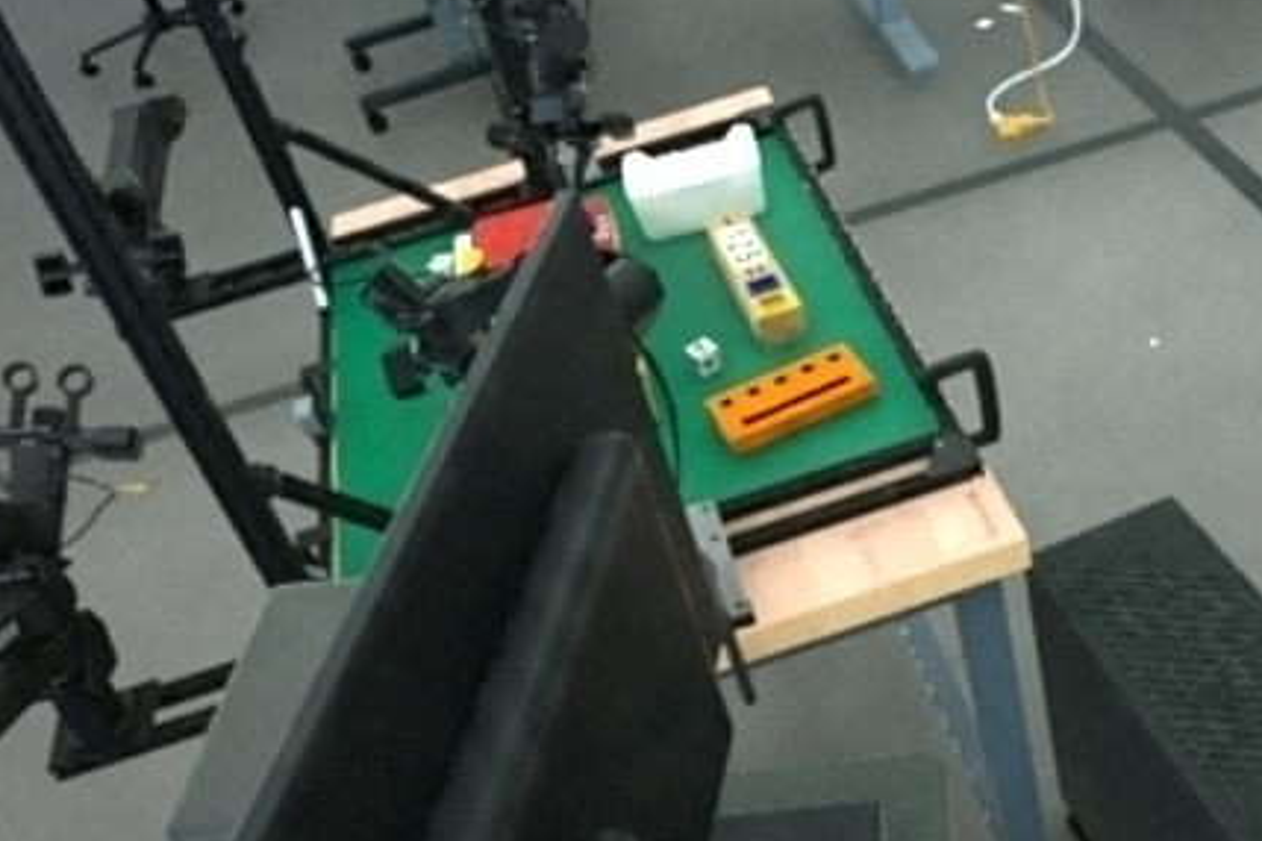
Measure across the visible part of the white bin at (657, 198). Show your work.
Actual span ~ 18.4 cm
Edges: (633, 200), (758, 168)
Span in the image = sqrt((758 - 633)**2 + (200 - 168)**2) = 129 px
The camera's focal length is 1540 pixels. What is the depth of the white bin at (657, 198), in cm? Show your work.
Distance = focal length * actual span / span in the image = 1540 * 18.4 / 129 = 219.7 cm
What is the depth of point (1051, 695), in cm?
212.7
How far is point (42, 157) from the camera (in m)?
1.31
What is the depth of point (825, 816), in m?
1.13
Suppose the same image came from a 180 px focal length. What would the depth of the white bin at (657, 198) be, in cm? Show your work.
Distance = focal length * actual span / span in the image = 180 * 18.4 / 129 = 25.7 cm
